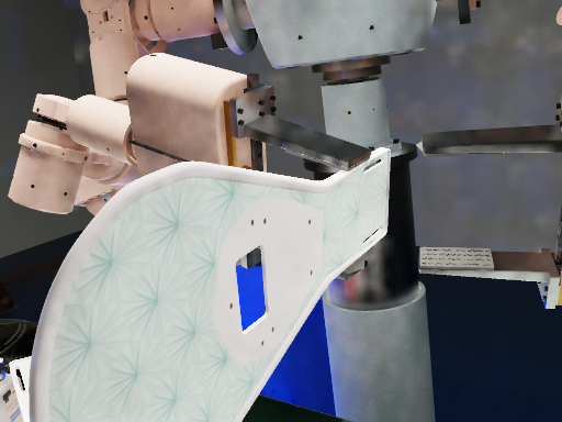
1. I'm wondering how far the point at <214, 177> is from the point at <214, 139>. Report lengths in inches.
The estimated distance from the point at <214, 177> to the point at <214, 139> is 5.7 inches.
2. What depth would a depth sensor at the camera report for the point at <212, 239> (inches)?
The point at <212, 239> has a depth from the camera of 11.8 inches.
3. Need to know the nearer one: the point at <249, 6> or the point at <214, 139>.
Comparing the point at <249, 6> and the point at <214, 139>, the smaller distance from the camera belongs to the point at <214, 139>.
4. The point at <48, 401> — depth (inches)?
The distance from the camera to the point at <48, 401> is 9.9 inches.
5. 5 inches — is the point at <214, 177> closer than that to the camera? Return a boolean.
false
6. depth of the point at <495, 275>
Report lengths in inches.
The point at <495, 275> appears at a camera distance of 17.0 inches.
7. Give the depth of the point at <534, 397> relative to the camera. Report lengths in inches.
The camera depth at the point at <534, 397> is 83.6 inches.
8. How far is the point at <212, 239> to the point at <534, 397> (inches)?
The estimated distance from the point at <534, 397> to the point at <212, 239> is 83.6 inches.
